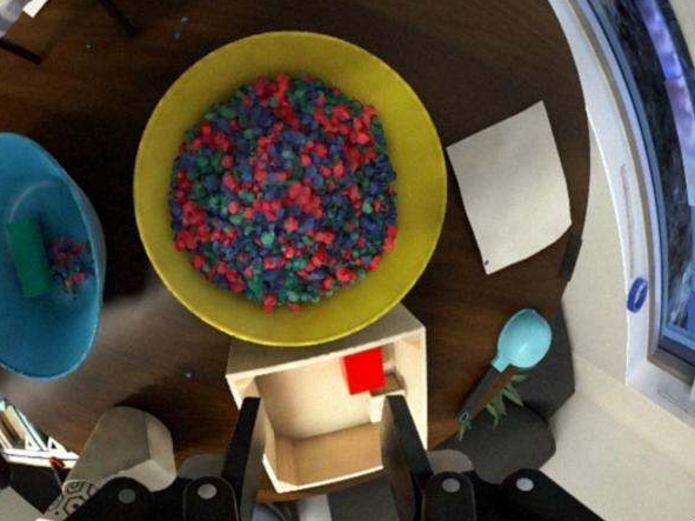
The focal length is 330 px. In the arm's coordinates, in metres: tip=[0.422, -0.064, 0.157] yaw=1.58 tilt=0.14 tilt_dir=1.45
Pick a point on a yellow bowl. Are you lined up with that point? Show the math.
Yellow bowl: pixel (276, 57)
Spot straight below the gripper: (297, 309)
Offset right in the image ≈ -0.012 m
Offset up in the image ≈ 0.152 m
Image right, in the arm's axes = (cos(yaw), sin(yaw)) = (cos(1.58), sin(1.58)) = (-0.009, 1.000)
Image up, in the arm's axes = (-sin(yaw), cos(yaw)) = (-1.000, -0.009)
Move = offset right × image right + offset up × image up = -0.012 × (-0.009, 1.000) + 0.152 × (-1.000, -0.009) = (-0.152, -0.013) m
New position = tip + move = (0.422, -0.064) + (-0.152, -0.013) = (0.270, -0.077) m
Distance to move = √((-0.152)² + (-0.013)²) = 0.153 m
Lined up (within 0.02 m)? 0.153 ≥ 0.02, so no
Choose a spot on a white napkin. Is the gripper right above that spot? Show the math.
White napkin: pixel (516, 222)
Spot straight below the gripper: (297, 309)
Offset right in the image ≈ 0.203 m
Offset up in the image ≈ 0.048 m
Image right, in the arm's axes = (cos(yaw), sin(yaw)) = (cos(1.58), sin(1.58)) = (-0.009, 1.000)
Image up, in the arm's axes = (-sin(yaw), cos(yaw)) = (-1.000, -0.009)
Move = offset right × image right + offset up × image up = 0.203 × (-0.009, 1.000) + 0.048 × (-1.000, -0.009) = (-0.050, 0.203) m
New position = tip + move = (0.422, -0.064) + (-0.050, 0.203) = (0.372, 0.139) m
Distance to move = √((-0.050)² + 0.203²) = 0.209 m
Lined up (within 0.02 m)? 0.209 ≥ 0.02, so no
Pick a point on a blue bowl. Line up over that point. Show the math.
Blue bowl: pixel (44, 335)
Spot straight below the gripper: (297, 309)
Offset right in the image ≈ -0.209 m
Offset up in the image ≈ -0.033 m
Image right, in the arm's axes = (cos(yaw), sin(yaw)) = (cos(1.58), sin(1.58)) = (-0.009, 1.000)
Image up, in the arm's axes = (-sin(yaw), cos(yaw)) = (-1.000, -0.009)
Move = offset right × image right + offset up × image up = -0.209 × (-0.009, 1.000) + (-0.033) × (-1.000, -0.009) = (0.035, -0.209) m
New position = tip + move = (0.422, -0.064) + (0.035, -0.209) = (0.457, -0.273) m
Distance to move = √(0.035² + (-0.209)²) = 0.212 m
Already lined up (within 0.02 m)? 0.212 ≥ 0.02, so no
